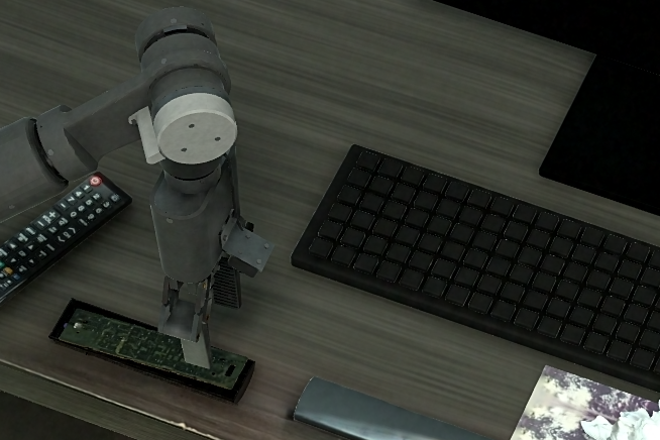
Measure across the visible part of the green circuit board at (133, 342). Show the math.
True size ≈ 15.6 cm
Edge pixels: (65, 323), (240, 373)
Apparent size = √((240 - 65)² + (373 - 323)²) = 182 px
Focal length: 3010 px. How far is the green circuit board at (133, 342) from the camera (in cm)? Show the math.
Distance from the camera = focal length · true size / apparent size = 3010 · 15.6 / 182 = 258.0 cm
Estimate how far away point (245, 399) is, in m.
2.503
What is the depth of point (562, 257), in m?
2.592
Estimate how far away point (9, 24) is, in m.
2.718
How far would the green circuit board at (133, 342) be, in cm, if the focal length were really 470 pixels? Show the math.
Distance from the camera = focal length · true size / apparent size = 470 · 15.6 / 182 = 40.3 cm
